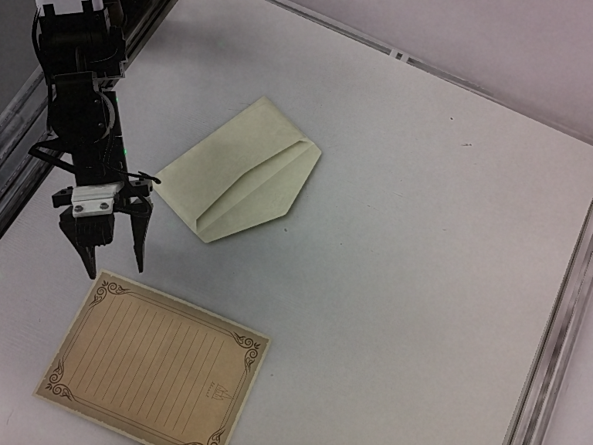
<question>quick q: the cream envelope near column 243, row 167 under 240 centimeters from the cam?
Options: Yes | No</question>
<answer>Yes</answer>
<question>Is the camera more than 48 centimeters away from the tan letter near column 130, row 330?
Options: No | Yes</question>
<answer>Yes</answer>
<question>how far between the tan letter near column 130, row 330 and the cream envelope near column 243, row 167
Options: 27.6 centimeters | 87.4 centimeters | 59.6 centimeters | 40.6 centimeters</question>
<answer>27.6 centimeters</answer>
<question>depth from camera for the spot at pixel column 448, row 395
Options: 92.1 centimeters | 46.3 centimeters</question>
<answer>92.1 centimeters</answer>
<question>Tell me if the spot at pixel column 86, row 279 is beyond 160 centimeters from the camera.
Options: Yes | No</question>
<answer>No</answer>
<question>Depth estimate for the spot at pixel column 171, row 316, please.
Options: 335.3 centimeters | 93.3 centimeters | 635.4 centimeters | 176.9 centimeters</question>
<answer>93.3 centimeters</answer>
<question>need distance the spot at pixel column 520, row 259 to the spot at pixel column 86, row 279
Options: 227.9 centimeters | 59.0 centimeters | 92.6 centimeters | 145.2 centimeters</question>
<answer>59.0 centimeters</answer>
